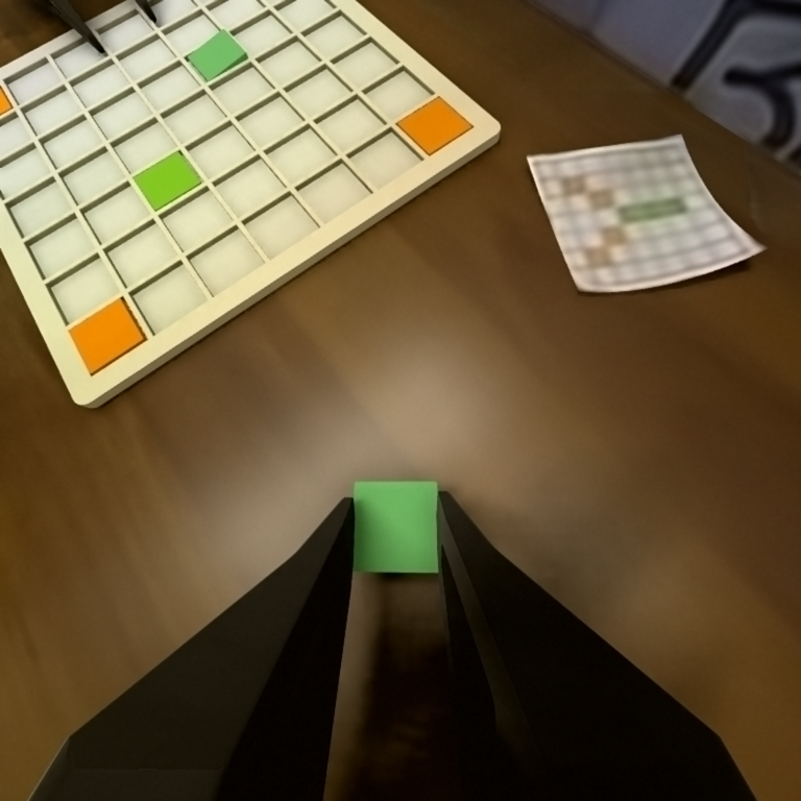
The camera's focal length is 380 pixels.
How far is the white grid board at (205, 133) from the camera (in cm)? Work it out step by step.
Physical size ≈ 22.7 cm
Opposite edges: (8, 264), (377, 19)
Apparent size = sqrt((377 - 8)^2 + (264 - 19)^2) = 443 px
Depth = focal length * physical size / apparent size = 380 * 22.7 / 443 = 19.5 cm
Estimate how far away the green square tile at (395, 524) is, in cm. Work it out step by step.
Physical size ≈ 2.6 cm
Opposite edges: (395, 481), (395, 572)
Apparent size = 572 - 481 = 91 px
Depth = focal length * physical size / apparent size = 380 * 2.6 / 91 = 10.9 cm
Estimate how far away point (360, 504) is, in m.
0.12
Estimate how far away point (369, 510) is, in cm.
11.5
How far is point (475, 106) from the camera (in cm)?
18.5
